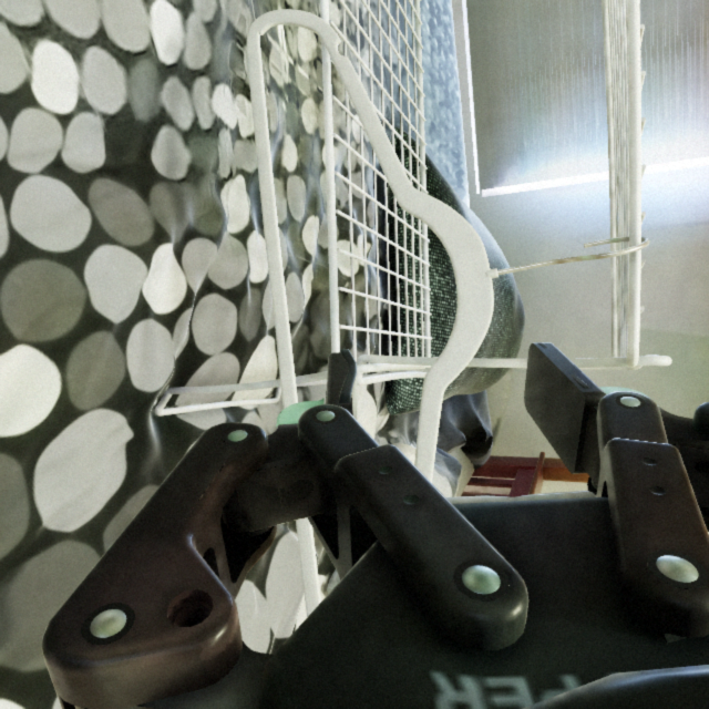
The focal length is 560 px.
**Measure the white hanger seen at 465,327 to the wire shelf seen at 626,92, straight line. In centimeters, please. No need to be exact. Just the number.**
22

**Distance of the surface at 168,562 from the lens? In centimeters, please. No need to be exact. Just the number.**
8

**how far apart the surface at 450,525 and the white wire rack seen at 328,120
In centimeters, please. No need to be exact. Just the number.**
37

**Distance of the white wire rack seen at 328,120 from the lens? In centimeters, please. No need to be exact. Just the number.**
39

